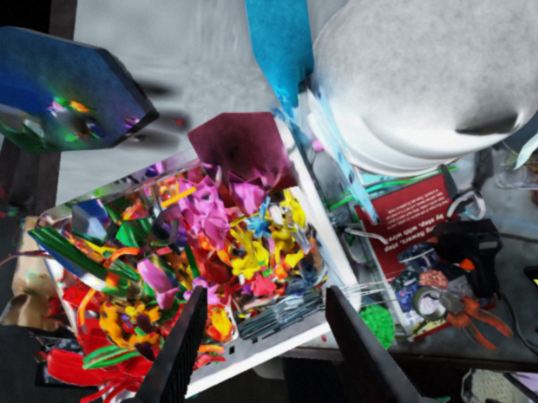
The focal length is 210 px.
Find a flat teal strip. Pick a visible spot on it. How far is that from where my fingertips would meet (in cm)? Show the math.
Where the fingertips would meet: pixel (265, 289), depth ≈ 14.9 cm
Flat teal strip: pixel (275, 40), depth ≈ 35.3 cm
Forward = object depth − fingertip depth = 35.3 − 14.9 = 20.4 cm
Right of the fingertips ≈ 2.8 cm
Down from the fingertips ≈ -30.0 cm
Total distance = √(forward² + right² + down²) = √(20.4² + 2.8² + (-30.0)²) = 36.4 cm
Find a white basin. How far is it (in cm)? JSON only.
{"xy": [478, 41], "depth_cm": 25.5}
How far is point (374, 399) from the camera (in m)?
0.081
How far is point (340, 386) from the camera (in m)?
0.624
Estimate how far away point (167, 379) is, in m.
0.080
